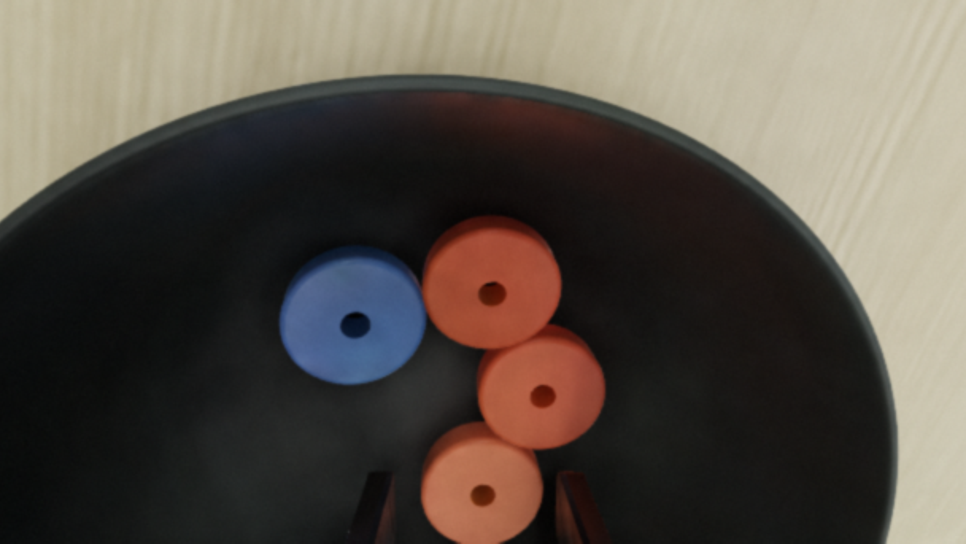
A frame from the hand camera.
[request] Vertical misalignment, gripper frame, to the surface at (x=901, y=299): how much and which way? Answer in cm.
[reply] 5.0 cm up
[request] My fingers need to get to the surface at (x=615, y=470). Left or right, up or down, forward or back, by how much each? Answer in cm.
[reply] 4.3 cm right, 0.3 cm up and 0.6 cm forward
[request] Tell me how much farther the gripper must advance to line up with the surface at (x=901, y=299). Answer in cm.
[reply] around 2.7 cm
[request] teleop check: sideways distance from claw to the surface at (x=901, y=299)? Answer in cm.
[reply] 14.4 cm right
